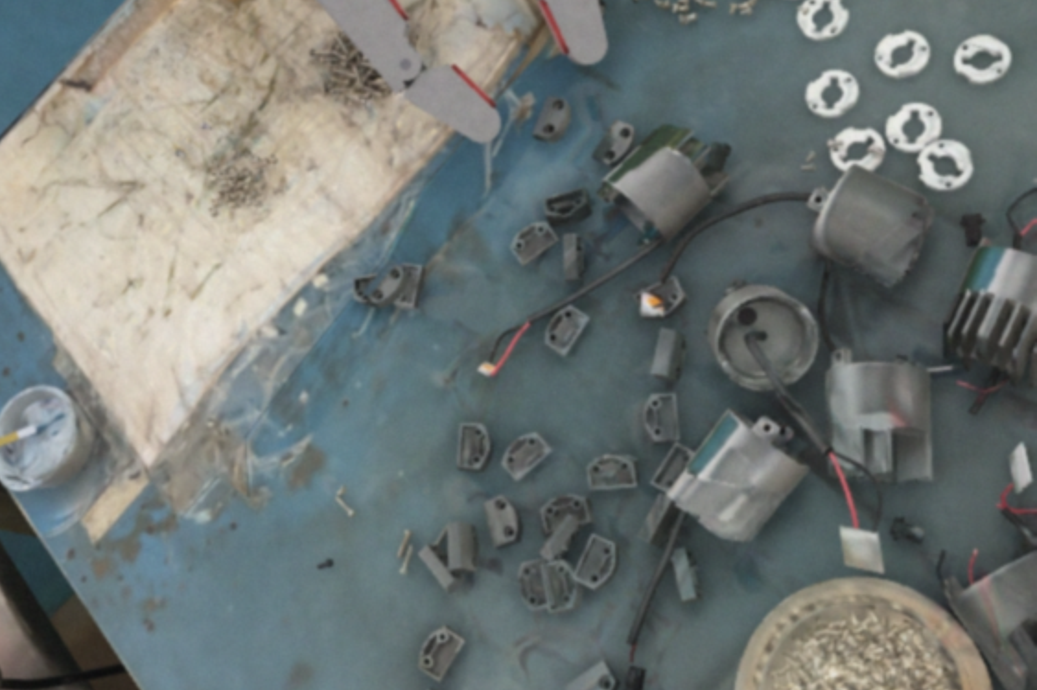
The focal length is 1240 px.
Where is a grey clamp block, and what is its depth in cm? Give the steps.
Pixel: (549, 116)
Opposite edges: (546, 141), (561, 97)
Size in pixels = sqrt((561 - 546)**2 + (141 - 97)**2) = 46 px
True size ~ 2.5 cm
Depth = focal length * true size / size in pixels = 1240 * 2.5 / 46 = 67.4 cm
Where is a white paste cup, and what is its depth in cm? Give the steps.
Pixel: (70, 433)
Opposite edges: (0, 480), (77, 403)
Size in pixels = sqrt((77 - 0)**2 + (480 - 403)**2) = 109 px
True size ~ 6.2 cm
Depth = focal length * true size / size in pixels = 1240 * 6.2 / 109 = 70.5 cm
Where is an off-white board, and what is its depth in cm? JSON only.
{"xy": [100, 276], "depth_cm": 74.7}
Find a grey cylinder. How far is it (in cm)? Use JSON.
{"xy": [730, 483], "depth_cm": 53.9}
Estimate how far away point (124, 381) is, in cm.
71.2
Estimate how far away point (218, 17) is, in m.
0.784
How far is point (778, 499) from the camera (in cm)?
54.7
